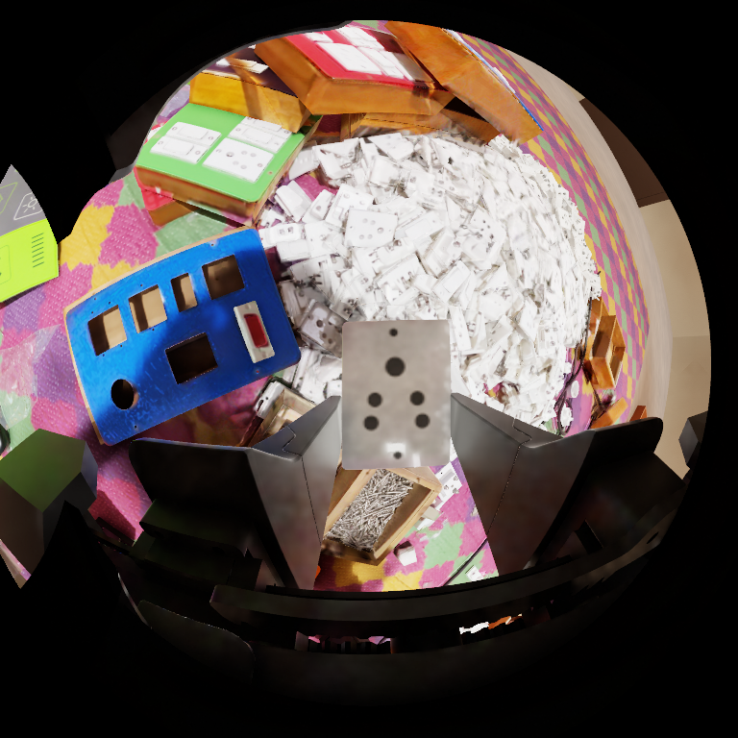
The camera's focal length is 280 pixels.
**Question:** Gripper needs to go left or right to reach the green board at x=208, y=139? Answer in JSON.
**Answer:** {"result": "left"}

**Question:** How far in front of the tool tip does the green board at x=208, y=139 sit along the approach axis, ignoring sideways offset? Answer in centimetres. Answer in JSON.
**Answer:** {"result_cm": 15.5}

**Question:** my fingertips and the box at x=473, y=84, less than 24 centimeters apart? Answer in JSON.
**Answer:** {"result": false}

